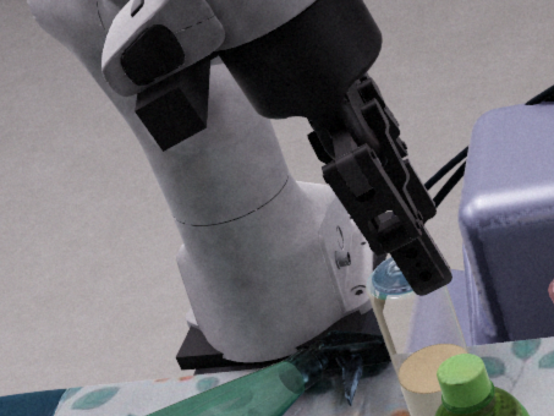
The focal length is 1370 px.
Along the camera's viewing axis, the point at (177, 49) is 0.656 meters out.
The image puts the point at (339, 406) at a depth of 1.147 meters.
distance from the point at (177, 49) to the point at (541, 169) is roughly 0.711 meters
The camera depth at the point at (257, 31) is 0.644 meters.
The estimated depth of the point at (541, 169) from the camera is 1.301 meters.
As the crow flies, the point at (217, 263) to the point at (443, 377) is 0.421 meters.
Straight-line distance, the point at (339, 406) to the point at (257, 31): 0.565 meters.
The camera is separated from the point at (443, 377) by 0.800 meters.
